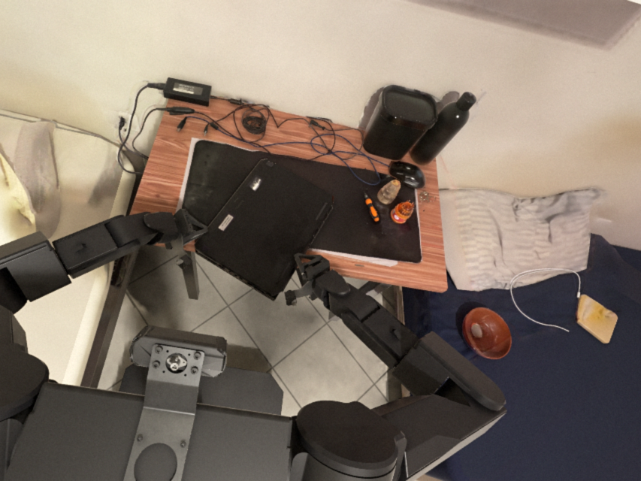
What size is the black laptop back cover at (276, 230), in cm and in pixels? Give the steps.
True size ≈ 26.6 cm
Edges: (227, 201), (308, 249)
Size in the image = √((308 − 227)² + (249 − 201)²) = 94 px
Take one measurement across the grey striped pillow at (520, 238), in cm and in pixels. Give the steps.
True size ≈ 36.8 cm
Edges: (520, 198), (521, 286)
Size in the image = √((521 − 520)² + (286 − 198)²) = 88 px
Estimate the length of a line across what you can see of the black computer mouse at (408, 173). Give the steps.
True size ≈ 12.6 cm
Edges: (391, 165), (426, 182)
Size in the image = √((426 − 391)² + (182 − 165)²) = 39 px
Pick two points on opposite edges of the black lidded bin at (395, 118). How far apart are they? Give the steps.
True size ≈ 16.5 cm
Edges: (373, 113), (423, 133)
Size in the image = √((423 − 373)² + (133 − 113)²) = 54 px
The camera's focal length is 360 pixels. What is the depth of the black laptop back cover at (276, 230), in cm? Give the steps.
Distance = focal length × true size ÷ size in the image = 360 × 26.6 ÷ 94 = 101.9 cm
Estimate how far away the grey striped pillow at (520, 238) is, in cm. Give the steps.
Distance = focal length × true size ÷ size in the image = 360 × 36.8 ÷ 88 = 150.5 cm
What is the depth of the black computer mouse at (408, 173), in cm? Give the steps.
Distance = focal length × true size ÷ size in the image = 360 × 12.6 ÷ 39 = 116.3 cm
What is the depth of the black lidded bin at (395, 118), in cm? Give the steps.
Distance = focal length × true size ÷ size in the image = 360 × 16.5 ÷ 54 = 110.0 cm
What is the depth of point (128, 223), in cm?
78.1
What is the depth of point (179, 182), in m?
1.05
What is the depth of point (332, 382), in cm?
169.0
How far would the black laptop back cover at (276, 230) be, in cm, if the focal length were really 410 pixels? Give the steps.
Distance = focal length × true size ÷ size in the image = 410 × 26.6 ÷ 94 = 116.0 cm
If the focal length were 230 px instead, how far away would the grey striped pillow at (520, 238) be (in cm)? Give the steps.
Distance = focal length × true size ÷ size in the image = 230 × 36.8 ÷ 88 = 96.2 cm
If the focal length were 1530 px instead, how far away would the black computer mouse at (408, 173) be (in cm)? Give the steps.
Distance = focal length × true size ÷ size in the image = 1530 × 12.6 ÷ 39 = 494.3 cm
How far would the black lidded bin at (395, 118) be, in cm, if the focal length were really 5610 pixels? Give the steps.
Distance = focal length × true size ÷ size in the image = 5610 × 16.5 ÷ 54 = 1714.2 cm
